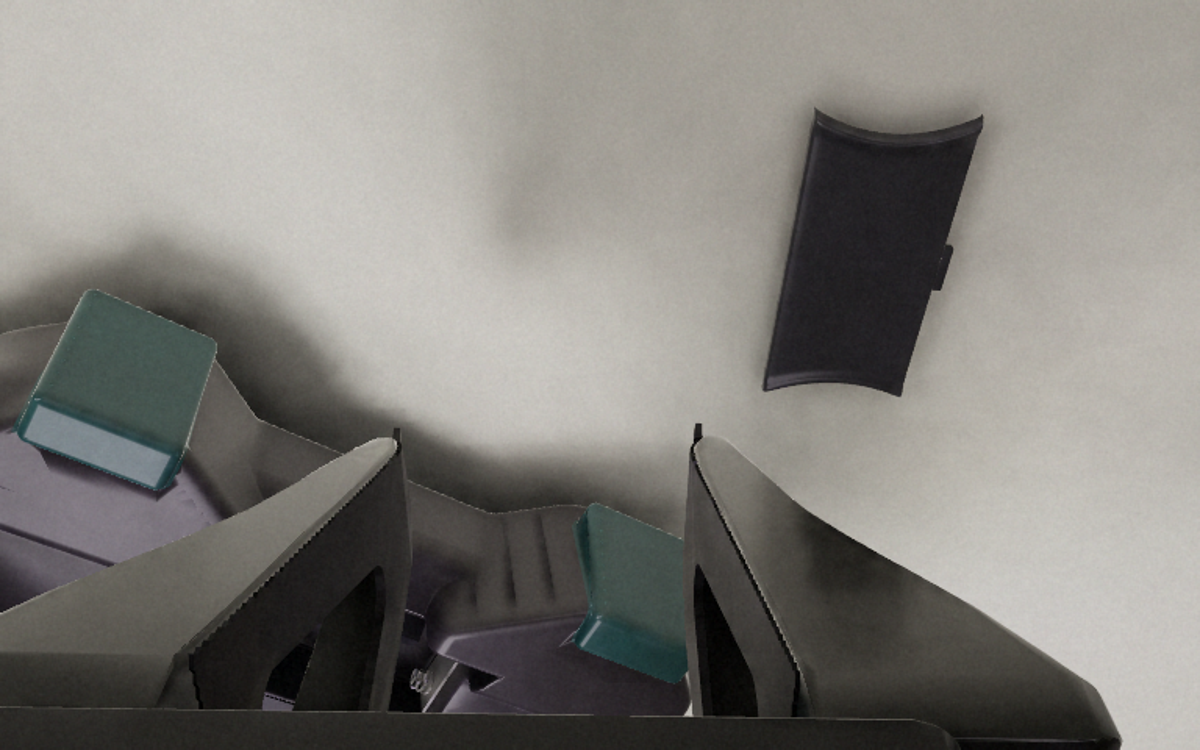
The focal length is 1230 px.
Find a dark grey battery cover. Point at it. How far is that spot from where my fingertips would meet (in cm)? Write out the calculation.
Where the fingertips would meet: pixel (547, 480), depth ≈ 15.3 cm
Dark grey battery cover: pixel (852, 255), depth ≈ 17.5 cm
Ahead = object depth - fingertip depth = 17.5 - 15.3 = 2.2 cm
Right of the fingertips ≈ 4.2 cm
Down from the fingertips ≈ -3.0 cm
Straight-line distance = sqrt(ahead^2 + right^2 + down^2) = sqrt(2.2^2 + 4.2^2 + (-3.0)^2) = 5.6 cm
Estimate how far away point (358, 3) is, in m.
0.152
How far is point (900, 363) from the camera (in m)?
0.189
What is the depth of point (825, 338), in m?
0.186
